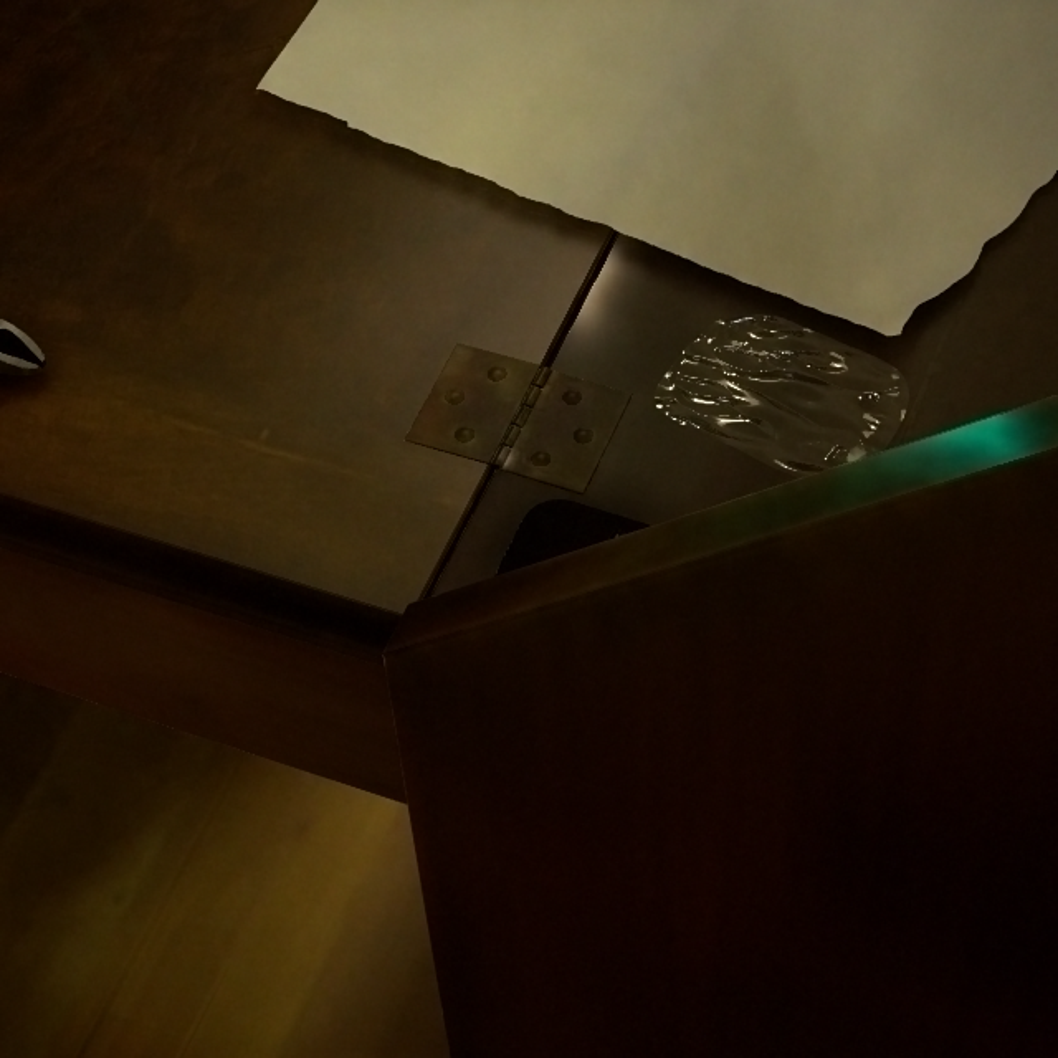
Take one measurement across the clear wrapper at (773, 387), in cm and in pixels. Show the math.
Actual size: about 7.2 cm
Edge pixels: (687, 347), (889, 442)
Apparent size = sqrt((889 - 687)^2 + (442 - 347)^2) = 223 px
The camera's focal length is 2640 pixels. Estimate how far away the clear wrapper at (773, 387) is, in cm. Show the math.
Distance from the camera = focal length * actual size / apparent size = 2640 * 7.2 / 223 = 85.2 cm
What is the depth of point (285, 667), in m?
0.852
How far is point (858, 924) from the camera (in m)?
0.777
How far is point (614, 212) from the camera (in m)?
0.875
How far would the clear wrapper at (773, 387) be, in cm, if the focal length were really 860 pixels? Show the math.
Distance from the camera = focal length * actual size / apparent size = 860 * 7.2 / 223 = 27.8 cm
